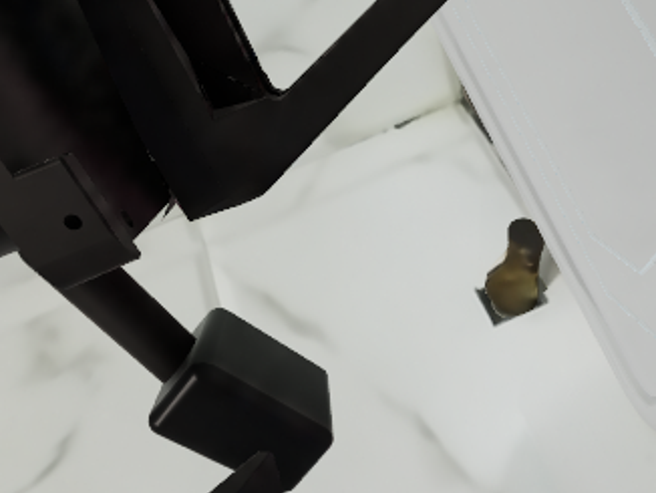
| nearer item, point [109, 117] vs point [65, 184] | Point [65, 184] |
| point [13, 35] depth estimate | 13.4 cm |
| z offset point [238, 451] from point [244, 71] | 2.2 cm |
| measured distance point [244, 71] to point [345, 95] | 2.0 cm |
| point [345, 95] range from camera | 13.3 cm |
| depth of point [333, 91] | 13.2 cm |
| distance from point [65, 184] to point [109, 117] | 6.0 cm |
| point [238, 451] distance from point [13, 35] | 9.8 cm |
